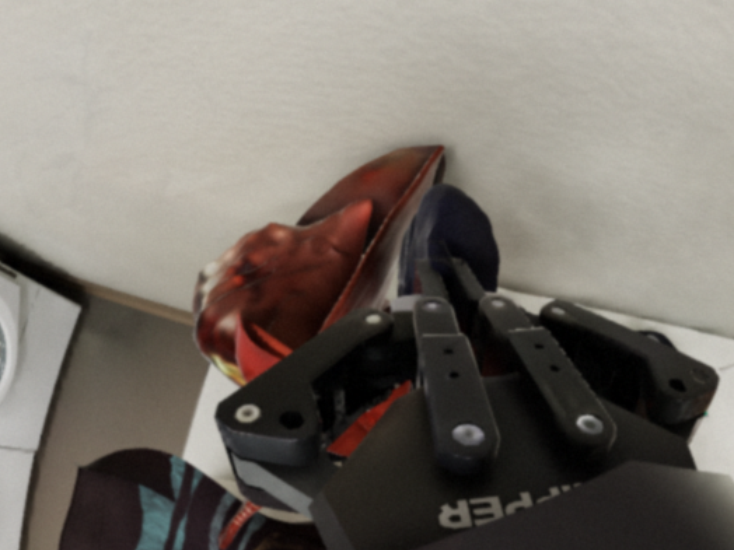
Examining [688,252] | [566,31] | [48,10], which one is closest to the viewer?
[566,31]

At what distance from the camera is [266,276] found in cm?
32.9

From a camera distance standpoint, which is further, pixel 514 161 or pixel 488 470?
pixel 514 161

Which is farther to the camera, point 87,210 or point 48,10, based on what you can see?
point 87,210

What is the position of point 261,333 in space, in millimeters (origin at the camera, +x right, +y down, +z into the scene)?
(-66, 36, 265)

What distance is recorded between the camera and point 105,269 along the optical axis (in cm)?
119.8

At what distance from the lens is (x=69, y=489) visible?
138.9cm

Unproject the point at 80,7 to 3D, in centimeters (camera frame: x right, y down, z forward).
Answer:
(-21.7, -20.5, 23.8)

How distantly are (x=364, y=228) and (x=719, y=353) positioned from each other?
0.493 meters

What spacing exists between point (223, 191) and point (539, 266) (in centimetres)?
36.9

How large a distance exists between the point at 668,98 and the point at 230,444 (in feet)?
0.902

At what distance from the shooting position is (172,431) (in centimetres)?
143.6

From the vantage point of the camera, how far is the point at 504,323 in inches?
4.61

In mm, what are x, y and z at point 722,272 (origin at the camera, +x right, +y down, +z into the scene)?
(352, -6, 334)

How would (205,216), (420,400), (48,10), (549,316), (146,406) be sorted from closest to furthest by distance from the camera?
(420,400), (549,316), (48,10), (205,216), (146,406)

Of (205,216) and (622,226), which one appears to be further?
(205,216)

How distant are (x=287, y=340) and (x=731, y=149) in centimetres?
32.8

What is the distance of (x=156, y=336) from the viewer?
1.591 metres

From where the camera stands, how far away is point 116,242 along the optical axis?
2.795ft

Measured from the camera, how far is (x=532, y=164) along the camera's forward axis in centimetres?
30.3

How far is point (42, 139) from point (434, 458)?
63.0cm

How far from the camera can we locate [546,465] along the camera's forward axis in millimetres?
73

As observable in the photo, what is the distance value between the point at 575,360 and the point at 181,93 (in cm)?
35.0
